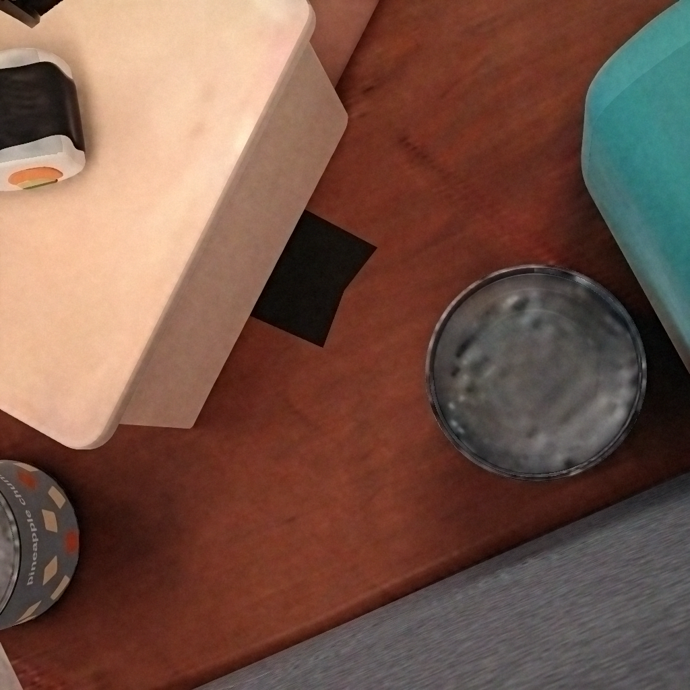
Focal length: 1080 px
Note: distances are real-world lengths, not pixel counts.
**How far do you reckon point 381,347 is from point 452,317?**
Close to 8 cm.

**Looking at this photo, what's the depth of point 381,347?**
40 cm from the camera.

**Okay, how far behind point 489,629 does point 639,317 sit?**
Close to 16 cm.

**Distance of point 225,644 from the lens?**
40 cm or so.

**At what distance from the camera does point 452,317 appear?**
Approximately 32 cm.

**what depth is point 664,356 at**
Maybe 38 cm.

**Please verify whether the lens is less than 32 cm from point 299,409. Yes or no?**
no

